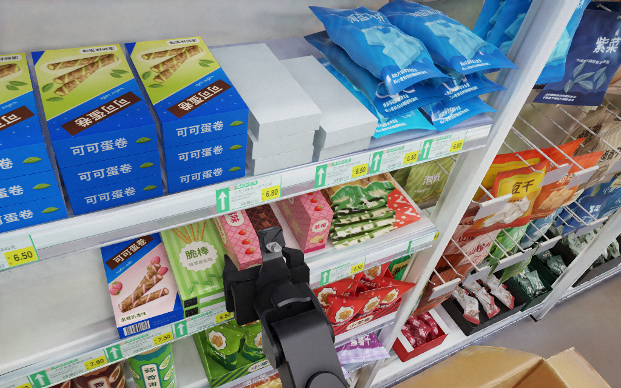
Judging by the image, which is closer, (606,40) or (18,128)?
(18,128)

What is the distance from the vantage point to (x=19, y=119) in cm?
40.0

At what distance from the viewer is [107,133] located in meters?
0.405

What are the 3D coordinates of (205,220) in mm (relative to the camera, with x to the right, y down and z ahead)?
(-163, 42, 733)

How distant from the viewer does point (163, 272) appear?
675mm

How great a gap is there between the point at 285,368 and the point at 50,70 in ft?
1.276

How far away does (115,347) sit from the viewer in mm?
633

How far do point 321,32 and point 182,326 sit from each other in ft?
1.533

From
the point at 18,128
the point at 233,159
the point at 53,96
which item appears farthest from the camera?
the point at 233,159

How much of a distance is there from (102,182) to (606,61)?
0.849 metres

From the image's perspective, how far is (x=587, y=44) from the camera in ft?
2.627

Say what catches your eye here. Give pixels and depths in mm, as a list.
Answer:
- blue bag [389,51]: 567 mm
- blue box [201,113]: 443 mm
- white box [286,144]: 517 mm

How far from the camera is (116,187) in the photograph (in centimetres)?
45.0

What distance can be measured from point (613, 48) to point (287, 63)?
0.599 metres

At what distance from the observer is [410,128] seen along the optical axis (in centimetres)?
60.1

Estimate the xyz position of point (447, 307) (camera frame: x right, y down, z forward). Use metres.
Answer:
(0.485, 0.403, 1.664)

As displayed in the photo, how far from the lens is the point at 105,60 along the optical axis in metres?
0.482

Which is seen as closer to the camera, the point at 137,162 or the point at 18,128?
the point at 18,128
